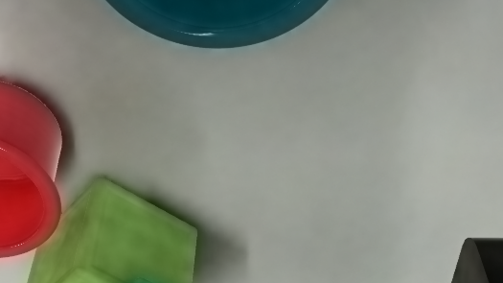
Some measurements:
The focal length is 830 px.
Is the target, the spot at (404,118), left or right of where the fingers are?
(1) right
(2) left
(1) right
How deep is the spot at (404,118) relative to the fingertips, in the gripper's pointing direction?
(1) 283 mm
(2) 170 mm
(2) 170 mm
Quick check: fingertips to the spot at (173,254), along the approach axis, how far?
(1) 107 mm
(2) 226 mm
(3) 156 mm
(3) 156 mm
